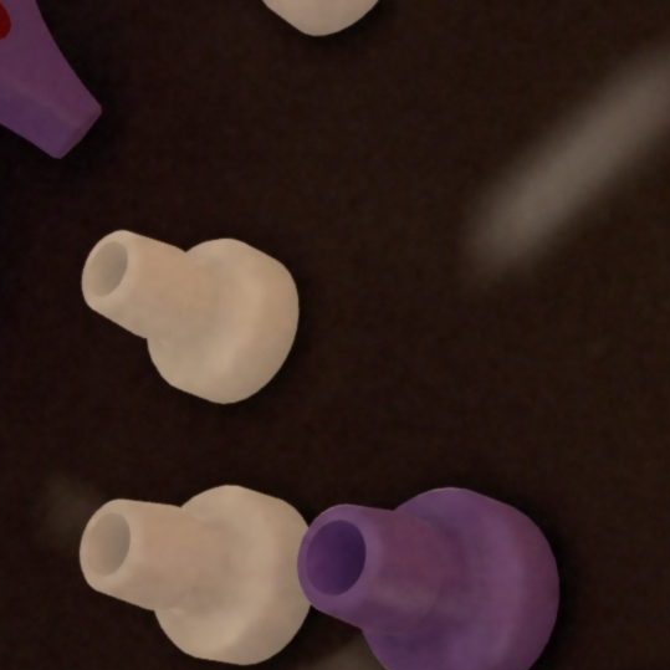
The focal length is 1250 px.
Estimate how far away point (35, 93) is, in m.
0.225
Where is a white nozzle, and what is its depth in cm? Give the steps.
Location: (216, 337)
Opposite edges: (89, 254), (288, 354)
Apparent size = √((288 − 89)² + (354 − 254)²) = 223 px
Real size ≈ 3.3 cm
Distance = focal length × real size ÷ apparent size = 1250 × 3.3 ÷ 223 = 18.5 cm
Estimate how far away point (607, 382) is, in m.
0.155
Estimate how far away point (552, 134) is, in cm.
17.1
